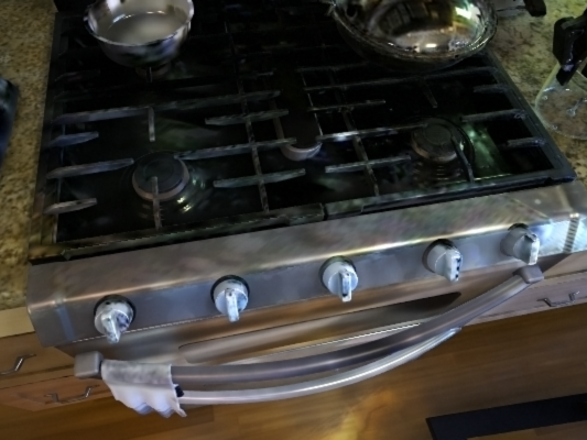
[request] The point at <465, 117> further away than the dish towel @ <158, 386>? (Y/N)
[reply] Y
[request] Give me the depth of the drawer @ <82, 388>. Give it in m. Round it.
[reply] 1.06 m
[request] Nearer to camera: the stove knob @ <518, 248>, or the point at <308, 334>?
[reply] the stove knob @ <518, 248>
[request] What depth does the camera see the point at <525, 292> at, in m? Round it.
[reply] 1.10 m
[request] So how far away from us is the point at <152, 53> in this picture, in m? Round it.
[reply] 0.63 m
